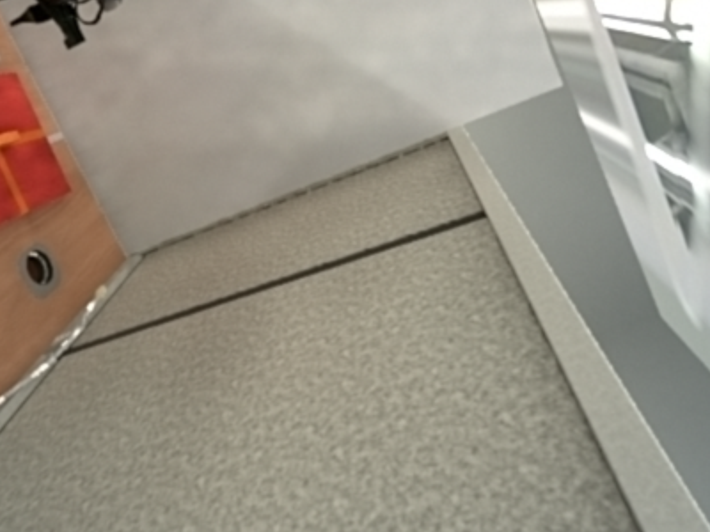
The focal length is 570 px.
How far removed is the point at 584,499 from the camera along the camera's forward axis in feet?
1.084

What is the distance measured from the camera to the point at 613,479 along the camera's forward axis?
335mm

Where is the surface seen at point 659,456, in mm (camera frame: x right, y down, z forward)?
(132, 81, 329)

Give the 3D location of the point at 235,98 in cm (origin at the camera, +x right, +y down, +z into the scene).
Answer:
(-20.1, -27.4, 85.7)

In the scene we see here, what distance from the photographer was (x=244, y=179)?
0.918 metres

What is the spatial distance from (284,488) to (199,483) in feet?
0.242

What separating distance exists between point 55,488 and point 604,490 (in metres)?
0.411

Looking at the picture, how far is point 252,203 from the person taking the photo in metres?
0.936

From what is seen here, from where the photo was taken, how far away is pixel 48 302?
767 millimetres

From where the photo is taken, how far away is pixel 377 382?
1.503 feet

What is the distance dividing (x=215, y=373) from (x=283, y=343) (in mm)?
71

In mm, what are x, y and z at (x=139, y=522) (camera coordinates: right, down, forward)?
(-160, 175, 416)

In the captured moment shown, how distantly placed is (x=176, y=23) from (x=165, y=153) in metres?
0.219

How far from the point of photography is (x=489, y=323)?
472mm

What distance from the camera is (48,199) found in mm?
786

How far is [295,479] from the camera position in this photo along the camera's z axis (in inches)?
15.82

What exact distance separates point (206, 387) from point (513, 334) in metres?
0.268
